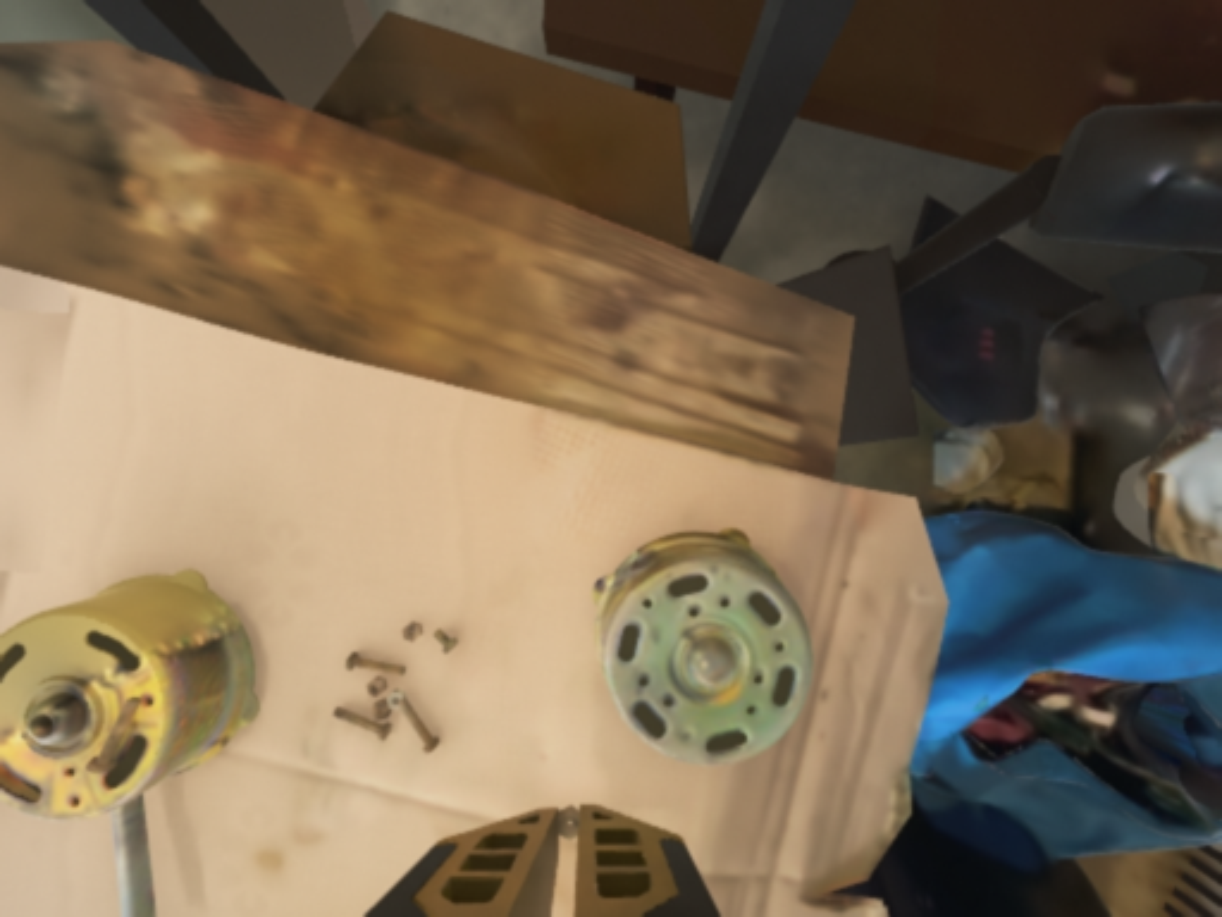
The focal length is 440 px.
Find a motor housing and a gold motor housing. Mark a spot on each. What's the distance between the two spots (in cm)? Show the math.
Motor housing: pixel (695, 595), depth: about 15.8 cm
Gold motor housing: pixel (58, 684), depth: about 15.4 cm
Gap across the image: about 22.5 cm
Depth gap = 15.8 - 15.4 = 0.4 cm
Straight-line distance = sqrt(gap across the image^2 + depth gap^2) = sqrt(22.5^2 + 0.4^2) = 22.5 cm
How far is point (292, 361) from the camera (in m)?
0.191
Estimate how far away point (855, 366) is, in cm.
52.3
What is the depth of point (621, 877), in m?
0.090
